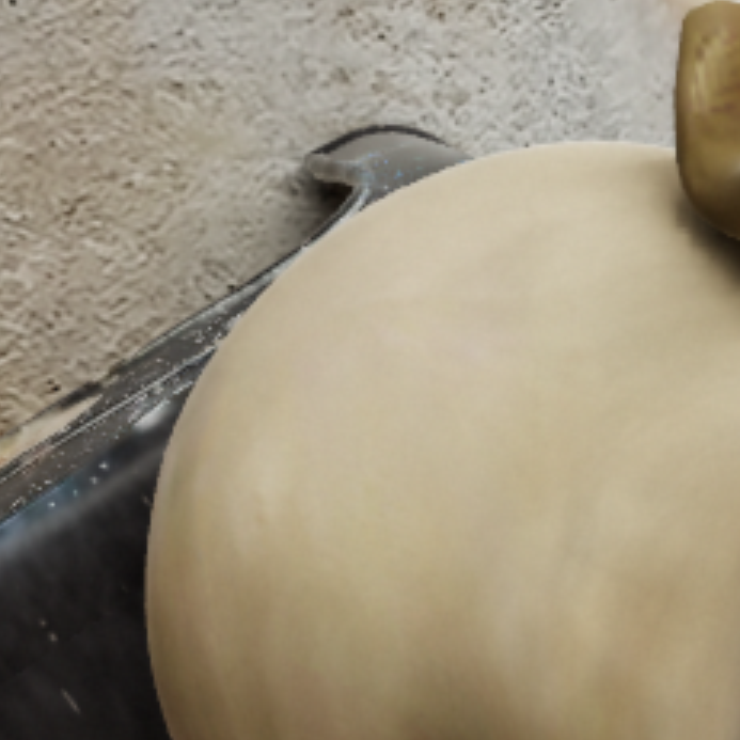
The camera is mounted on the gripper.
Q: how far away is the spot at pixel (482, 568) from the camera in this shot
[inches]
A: It's about 9 in away.
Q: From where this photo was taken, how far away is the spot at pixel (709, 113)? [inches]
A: Depth: 11 in.
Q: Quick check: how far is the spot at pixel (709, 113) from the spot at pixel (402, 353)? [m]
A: Approximately 0.06 m.
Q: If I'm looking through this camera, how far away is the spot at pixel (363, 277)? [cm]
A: The depth is 28 cm.
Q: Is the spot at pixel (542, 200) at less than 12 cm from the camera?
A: No.
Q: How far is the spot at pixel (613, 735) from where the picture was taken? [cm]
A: Roughly 19 cm from the viewpoint.
